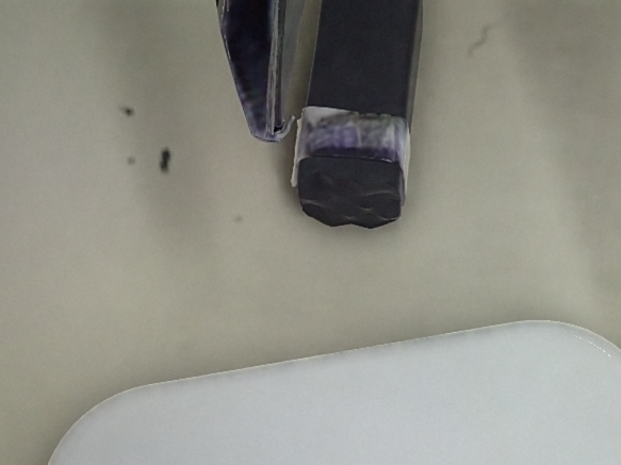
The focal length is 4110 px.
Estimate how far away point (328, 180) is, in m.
0.61
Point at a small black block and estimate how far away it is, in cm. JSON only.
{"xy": [349, 60], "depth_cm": 62.1}
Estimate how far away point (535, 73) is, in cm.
63.8
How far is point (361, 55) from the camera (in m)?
0.62
